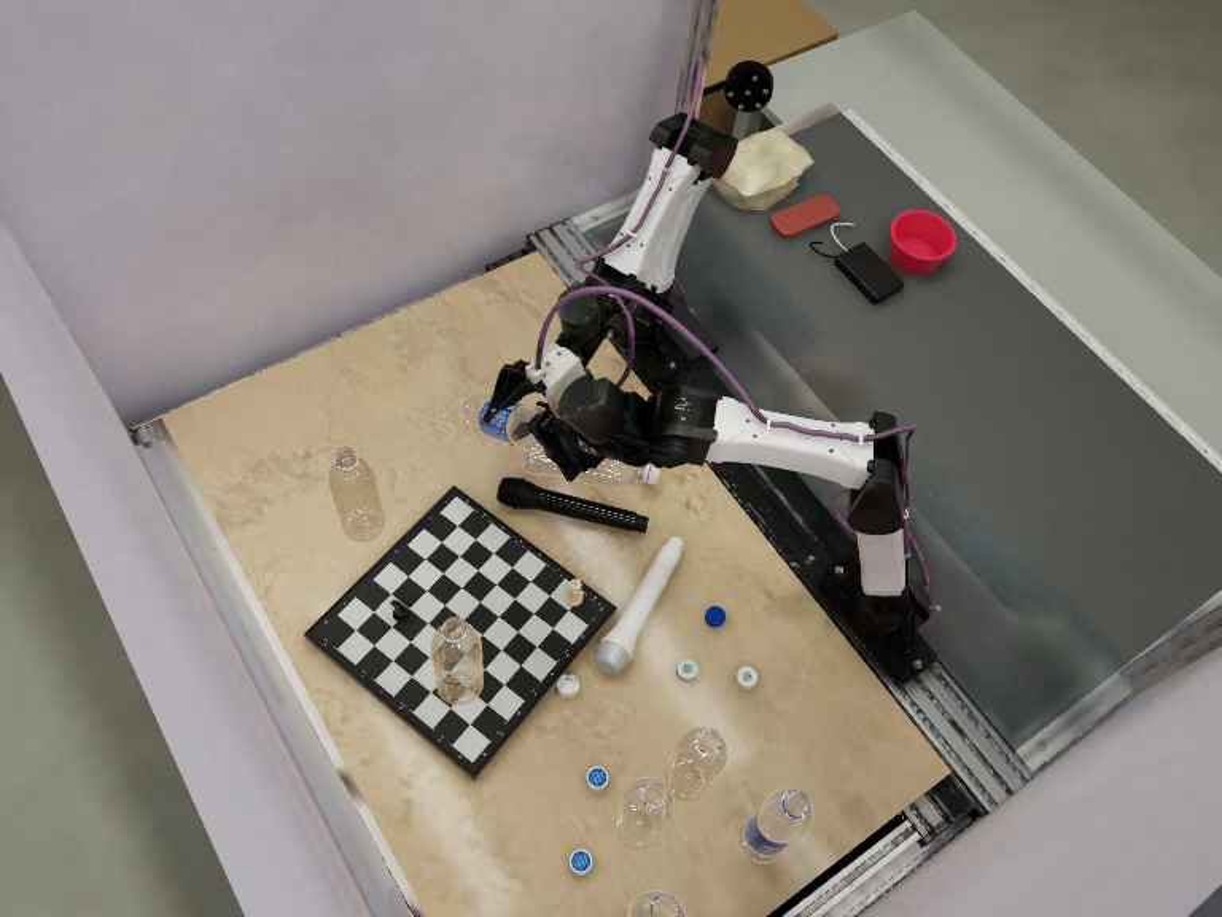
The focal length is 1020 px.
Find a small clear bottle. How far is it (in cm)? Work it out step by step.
Location: (637, 803)
Endpoints: (620, 801), (666, 824)
Size in the image = sqrt((666 - 620)^2 + (824 - 801)^2) = 51 px
Real size: about 6.1 cm
Depth = focal length * real size / size in the image = 1020 * 6.1 / 51 = 122.0 cm
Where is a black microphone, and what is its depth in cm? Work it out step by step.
Location: (532, 495)
Endpoints: (498, 489), (648, 519)
Size in the image = sqrt((648 - 498)^2 + (519 - 489)^2) = 153 px
Real size: about 23.3 cm
Depth = focal length * real size / size in the image = 1020 * 23.3 / 153 = 155.3 cm
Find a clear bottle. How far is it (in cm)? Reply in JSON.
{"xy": [774, 828], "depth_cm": 118.8}
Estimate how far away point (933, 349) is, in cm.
179.1
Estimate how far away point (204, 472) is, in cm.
156.6
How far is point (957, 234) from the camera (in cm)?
193.5
